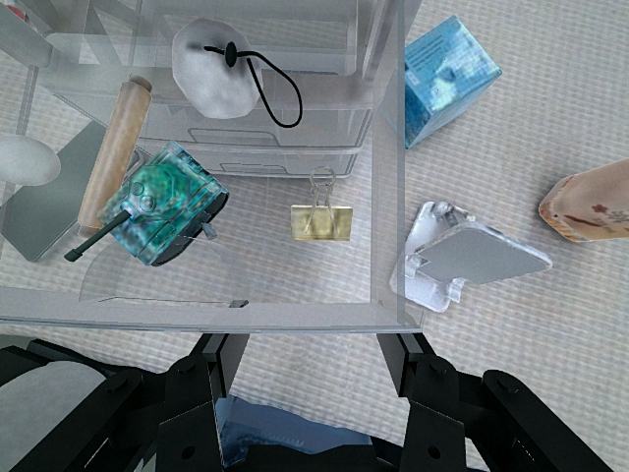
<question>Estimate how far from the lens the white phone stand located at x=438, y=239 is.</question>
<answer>Estimated at 18.1 cm.</answer>
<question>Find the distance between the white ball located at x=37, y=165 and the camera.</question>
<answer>I'd estimate 11.4 cm.</answer>
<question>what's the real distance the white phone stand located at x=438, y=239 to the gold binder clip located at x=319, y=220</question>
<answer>I get 11.4 cm.</answer>
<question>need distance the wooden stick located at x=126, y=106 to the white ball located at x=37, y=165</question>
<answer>My estimate is 5.1 cm.</answer>
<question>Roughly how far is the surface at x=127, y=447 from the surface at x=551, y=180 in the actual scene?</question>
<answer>Close to 40.7 cm.</answer>
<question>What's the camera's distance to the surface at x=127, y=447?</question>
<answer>About 7.1 cm.</answer>
